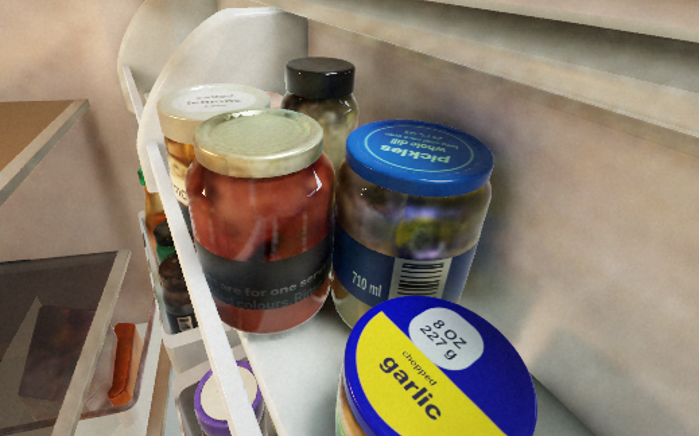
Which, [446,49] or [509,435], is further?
[446,49]

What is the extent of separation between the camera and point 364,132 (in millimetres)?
179

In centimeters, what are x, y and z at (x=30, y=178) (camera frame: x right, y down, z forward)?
(-50.9, -6.5, 56.1)

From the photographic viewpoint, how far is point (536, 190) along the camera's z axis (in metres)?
0.166

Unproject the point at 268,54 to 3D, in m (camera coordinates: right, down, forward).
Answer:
(-0.068, -0.136, 0.294)

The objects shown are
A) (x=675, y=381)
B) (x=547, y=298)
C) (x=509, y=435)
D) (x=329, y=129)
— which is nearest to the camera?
(x=509, y=435)

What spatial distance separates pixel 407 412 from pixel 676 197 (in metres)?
0.109

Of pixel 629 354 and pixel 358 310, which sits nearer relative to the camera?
pixel 629 354

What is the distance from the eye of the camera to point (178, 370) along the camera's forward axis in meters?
0.423

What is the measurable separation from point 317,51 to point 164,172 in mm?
153

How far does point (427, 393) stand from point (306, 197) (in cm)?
8.5

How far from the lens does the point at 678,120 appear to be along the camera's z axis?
3.94 inches

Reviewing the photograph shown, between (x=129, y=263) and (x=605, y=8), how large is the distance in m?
0.788

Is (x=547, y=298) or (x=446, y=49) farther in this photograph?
(x=547, y=298)

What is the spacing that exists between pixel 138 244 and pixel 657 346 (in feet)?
2.426

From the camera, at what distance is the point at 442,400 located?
12.8 centimetres

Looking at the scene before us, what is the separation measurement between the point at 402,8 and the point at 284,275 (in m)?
0.152

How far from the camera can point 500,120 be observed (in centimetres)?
17.0

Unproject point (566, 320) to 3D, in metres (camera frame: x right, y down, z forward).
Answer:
(0.093, 0.043, 0.173)

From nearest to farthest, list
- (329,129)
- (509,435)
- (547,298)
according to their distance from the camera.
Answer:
(509,435)
(547,298)
(329,129)

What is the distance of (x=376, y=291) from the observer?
0.179 m

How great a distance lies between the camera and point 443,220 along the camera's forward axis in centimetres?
15.2

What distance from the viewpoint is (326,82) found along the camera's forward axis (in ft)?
0.647
